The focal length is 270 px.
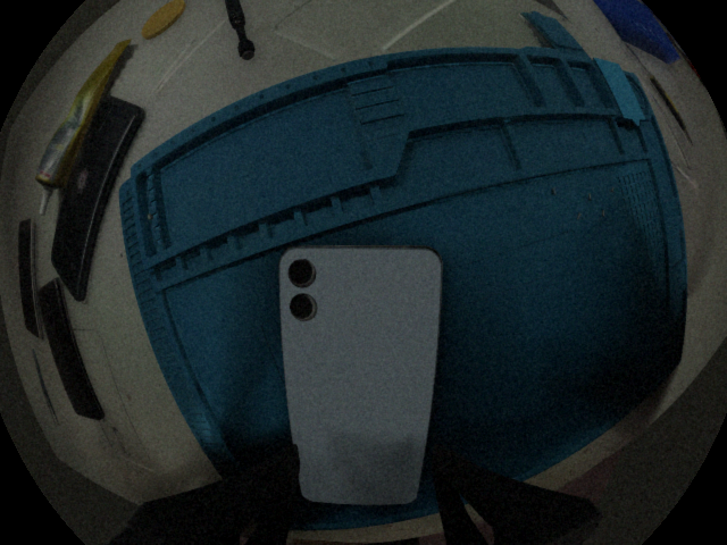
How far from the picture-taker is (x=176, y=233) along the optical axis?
13.0cm

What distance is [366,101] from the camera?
119 millimetres

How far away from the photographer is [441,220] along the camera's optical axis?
127 millimetres

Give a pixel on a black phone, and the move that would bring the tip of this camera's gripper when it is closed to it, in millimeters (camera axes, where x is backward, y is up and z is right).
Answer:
(73, 254), offset (-27, 95, -236)

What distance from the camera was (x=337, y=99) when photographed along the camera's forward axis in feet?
0.402

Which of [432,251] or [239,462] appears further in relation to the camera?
[239,462]

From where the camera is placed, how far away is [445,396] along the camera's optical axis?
0.135 metres

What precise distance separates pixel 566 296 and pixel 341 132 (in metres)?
0.159

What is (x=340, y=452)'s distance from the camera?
12.7cm

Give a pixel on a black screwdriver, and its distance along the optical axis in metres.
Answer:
(244, 43), 0.111 metres

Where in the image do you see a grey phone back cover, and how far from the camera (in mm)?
(374,420), 125 mm

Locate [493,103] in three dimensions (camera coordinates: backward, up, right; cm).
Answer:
(-12.1, 9.7, 7.5)

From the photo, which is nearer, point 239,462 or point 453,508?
point 453,508

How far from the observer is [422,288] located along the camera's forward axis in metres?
0.119

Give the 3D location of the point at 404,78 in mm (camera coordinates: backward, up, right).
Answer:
(-121, 107, 23)

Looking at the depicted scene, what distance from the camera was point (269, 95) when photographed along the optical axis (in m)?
0.113

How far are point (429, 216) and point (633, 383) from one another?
9.35 inches

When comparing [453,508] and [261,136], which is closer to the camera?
[453,508]

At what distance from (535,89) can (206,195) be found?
205 mm

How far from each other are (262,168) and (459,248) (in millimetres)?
109
